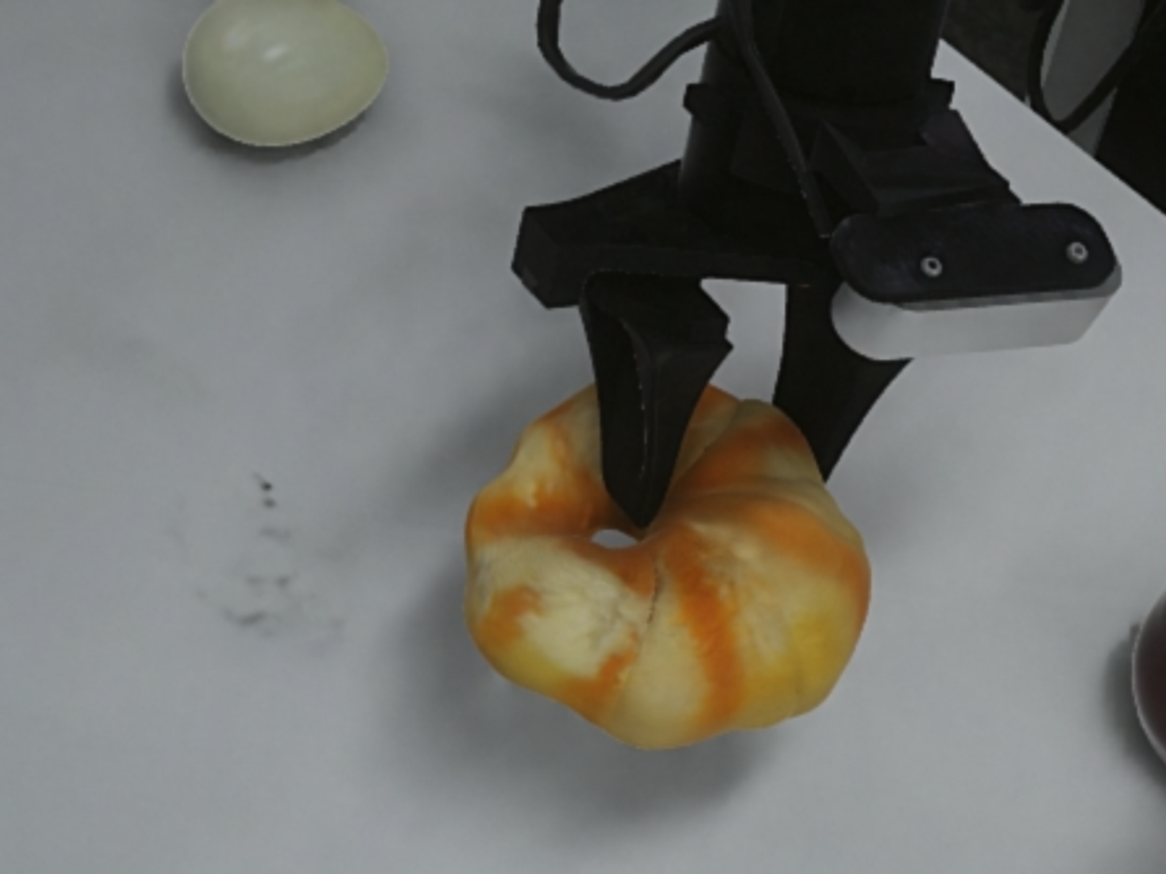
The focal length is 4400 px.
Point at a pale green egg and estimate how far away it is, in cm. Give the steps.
Pixel: (236, 66)
Edges: (182, 73), (385, 73)
Apparent span = 385 - 182 = 203 px
Physical span ~ 6.1 cm
Depth = focal length * physical span / apparent span = 4400 * 6.1 / 203 = 132.2 cm
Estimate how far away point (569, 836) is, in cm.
125.3
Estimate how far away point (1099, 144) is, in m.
1.82
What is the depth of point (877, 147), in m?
1.10
